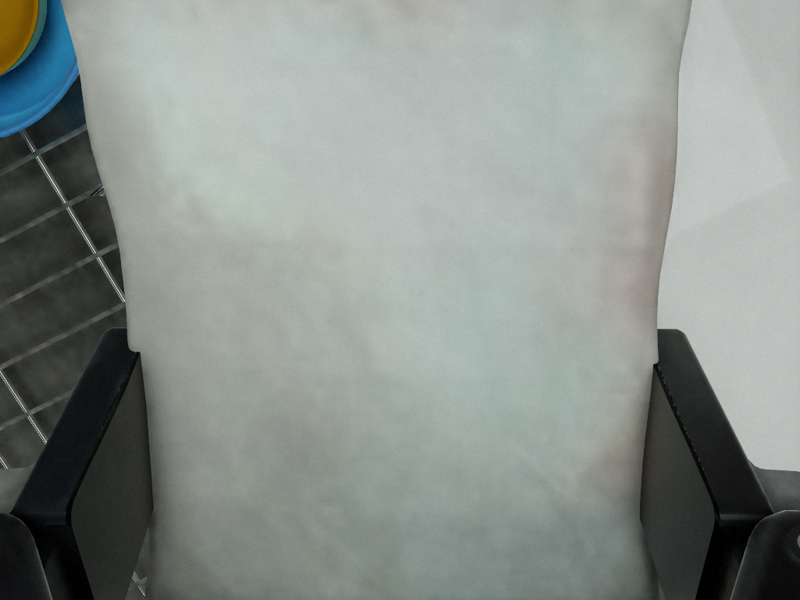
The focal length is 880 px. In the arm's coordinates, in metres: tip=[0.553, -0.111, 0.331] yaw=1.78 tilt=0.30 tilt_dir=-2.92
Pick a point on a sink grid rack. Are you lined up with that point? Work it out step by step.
Sink grid rack: at (41, 433)
Spot straight below the gripper: (399, 163)
Gap right in the image ≈ -0.183 m
Gap up in the image ≈ -0.139 m
Image right, in the arm's axes = (cos(yaw), sin(yaw)) = (cos(1.78), sin(1.78)) = (-0.208, 0.978)
Image up, in the arm's axes = (-sin(yaw), cos(yaw)) = (-0.978, -0.208)
Move = gap right * image right + gap up * image up = -0.183 * (-0.208, 0.978) + (-0.139) * (-0.978, -0.208) = (0.174, -0.150) m
Goal = tip + move = (0.553, -0.111) + (0.174, -0.150) = (0.727, -0.261) m
Length of the move = sqrt(0.174^2 + (-0.150)^2) = 0.230 m
Lined up (within 0.02 m)? 0.230 >= 0.02, so no
